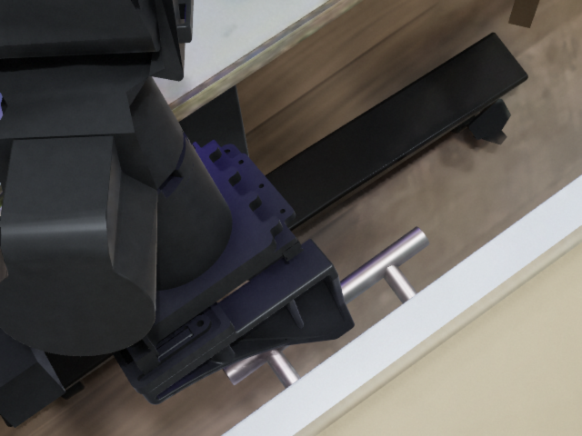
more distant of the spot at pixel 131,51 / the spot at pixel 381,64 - The spot at pixel 381,64.
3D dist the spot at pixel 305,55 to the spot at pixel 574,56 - 33.4 cm.
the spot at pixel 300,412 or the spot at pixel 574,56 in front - The spot at pixel 300,412.
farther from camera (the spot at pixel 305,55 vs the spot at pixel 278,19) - The spot at pixel 305,55.
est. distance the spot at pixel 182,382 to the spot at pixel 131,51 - 17.1 cm.
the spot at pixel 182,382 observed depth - 53.5 cm.
